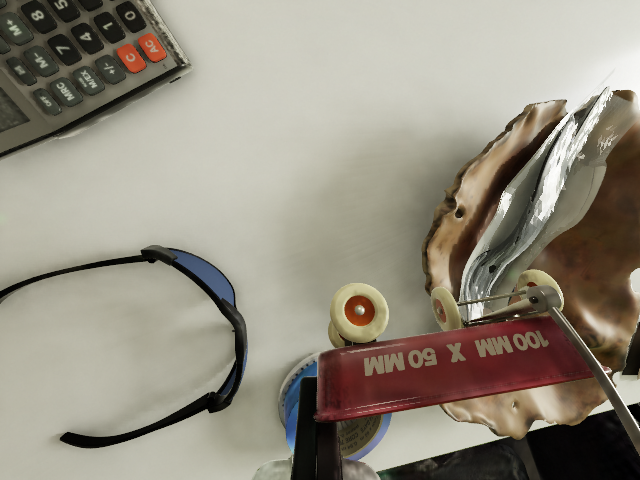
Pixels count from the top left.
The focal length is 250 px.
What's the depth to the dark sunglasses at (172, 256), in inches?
6.3in

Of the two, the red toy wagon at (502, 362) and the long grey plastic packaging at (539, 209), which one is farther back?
the long grey plastic packaging

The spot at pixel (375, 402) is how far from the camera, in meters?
0.076m

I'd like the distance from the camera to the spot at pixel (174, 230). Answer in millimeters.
189mm

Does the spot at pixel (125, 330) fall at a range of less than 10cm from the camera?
no

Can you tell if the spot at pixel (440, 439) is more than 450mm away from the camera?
no

